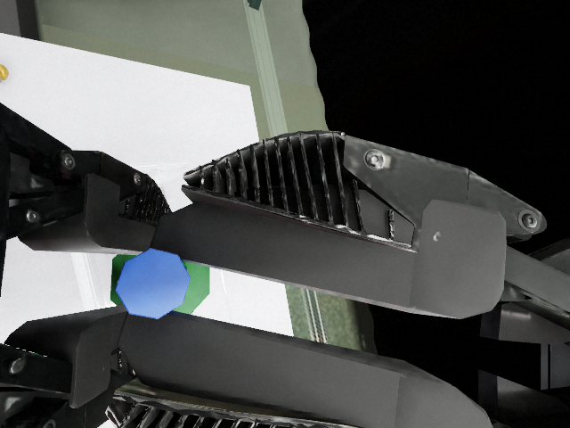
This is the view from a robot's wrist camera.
Question: Could you work out the distance between pixel (86, 389) and pixel (162, 246) (m)? Digits only.
Answer: 0.067

Question: Give the depth of pixel (274, 162) relative to the camera. Use m. Digits only.
Answer: 0.090

Question: Is the separation between pixel (466, 243) and the camera under 0.04 metres? Yes or no?
Answer: No.

Question: Seen from the camera, which is farther off, pixel (86, 389) or pixel (162, 246)?
Answer: pixel (86, 389)

Question: Along the viewing direction, how far away is pixel (472, 298) (m)? Digits only.
Answer: 0.069

Question: what is distance of pixel (419, 213) to the camera
Use m. Digits only.
Answer: 0.075

Question: Please report the distance between the lens and pixel (238, 226). Use m. Digits only.
Answer: 0.080

